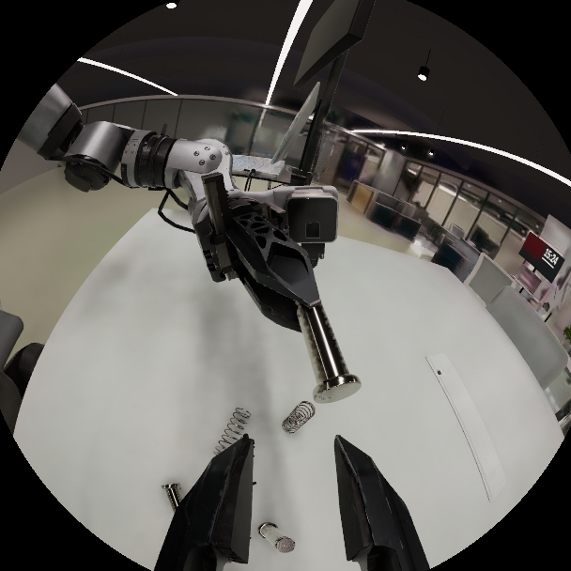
- nearer of the metal pin located at column 332, row 368 and the metal coil spring located at column 294, row 411: The metal pin
- nearer to lens (the spot at column 306, row 480 / the spot at column 471, row 325): The spot at column 306, row 480
- the spot at column 457, row 457 range from camera: 153 millimetres
